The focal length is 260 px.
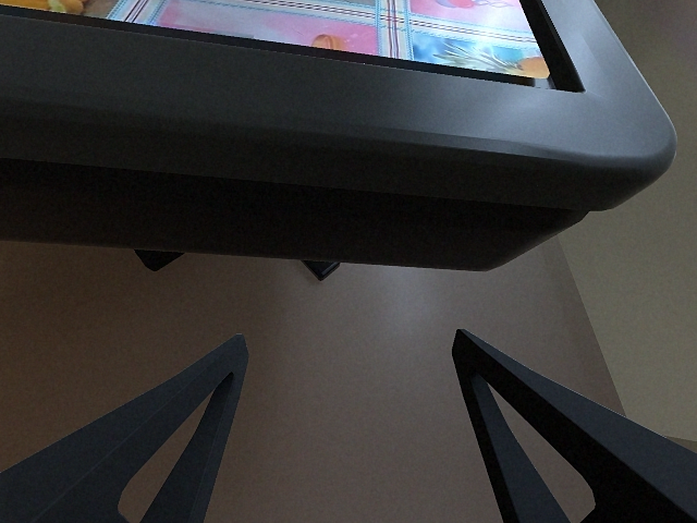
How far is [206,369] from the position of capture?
81 mm

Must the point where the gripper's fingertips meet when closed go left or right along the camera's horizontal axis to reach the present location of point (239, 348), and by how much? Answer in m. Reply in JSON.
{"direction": "left", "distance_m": 0.044}

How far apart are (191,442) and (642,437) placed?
118 millimetres

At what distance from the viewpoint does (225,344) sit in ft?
0.32

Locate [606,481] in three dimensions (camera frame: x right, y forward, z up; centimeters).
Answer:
(4.7, 4.8, -4.0)

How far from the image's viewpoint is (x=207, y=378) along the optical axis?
0.08m

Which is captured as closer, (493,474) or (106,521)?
(106,521)

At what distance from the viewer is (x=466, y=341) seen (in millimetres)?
98

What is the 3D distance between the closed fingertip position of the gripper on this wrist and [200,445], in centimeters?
6.1

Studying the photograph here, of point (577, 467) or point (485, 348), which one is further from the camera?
point (485, 348)

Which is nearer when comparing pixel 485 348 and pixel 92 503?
pixel 92 503

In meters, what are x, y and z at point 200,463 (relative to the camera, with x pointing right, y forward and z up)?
(-0.047, 0.083, -0.065)

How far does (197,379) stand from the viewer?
0.253 ft

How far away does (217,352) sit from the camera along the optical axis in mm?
91

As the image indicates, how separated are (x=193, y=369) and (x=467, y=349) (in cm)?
9.4

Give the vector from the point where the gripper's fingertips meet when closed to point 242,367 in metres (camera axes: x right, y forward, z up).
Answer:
(-0.044, -0.004, -0.009)

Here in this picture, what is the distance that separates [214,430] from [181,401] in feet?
0.09

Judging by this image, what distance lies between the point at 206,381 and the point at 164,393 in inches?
0.55

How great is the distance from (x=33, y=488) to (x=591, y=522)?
10.1 centimetres

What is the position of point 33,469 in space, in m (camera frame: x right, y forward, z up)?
(-0.057, 0.047, -0.037)

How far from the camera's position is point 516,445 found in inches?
3.29

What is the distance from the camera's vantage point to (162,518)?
2.96 inches

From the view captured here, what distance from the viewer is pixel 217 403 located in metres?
0.09
